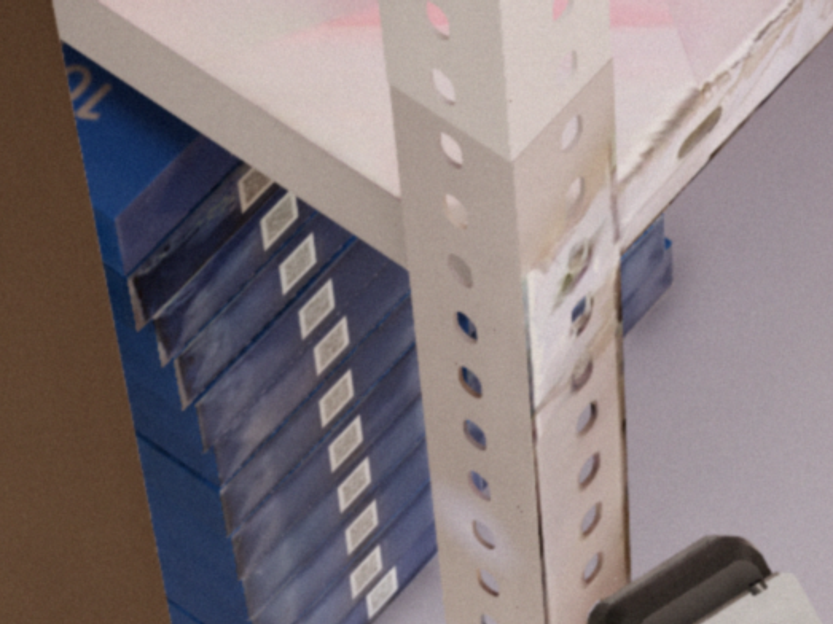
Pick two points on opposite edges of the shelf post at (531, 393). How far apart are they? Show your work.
True size ≈ 5.1 cm
Opposite edges: (422, 405), (624, 383)
Size in the image = √((624 - 422)² + (405 - 383)²) = 203 px
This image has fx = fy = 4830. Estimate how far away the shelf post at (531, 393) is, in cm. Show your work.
Distance from the camera = focal length · true size / size in the image = 4830 · 5.1 / 203 = 121.3 cm
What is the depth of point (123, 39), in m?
1.188
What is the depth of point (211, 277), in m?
1.281
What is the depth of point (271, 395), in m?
1.353
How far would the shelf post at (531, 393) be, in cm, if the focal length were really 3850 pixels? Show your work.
Distance from the camera = focal length · true size / size in the image = 3850 · 5.1 / 203 = 96.7 cm
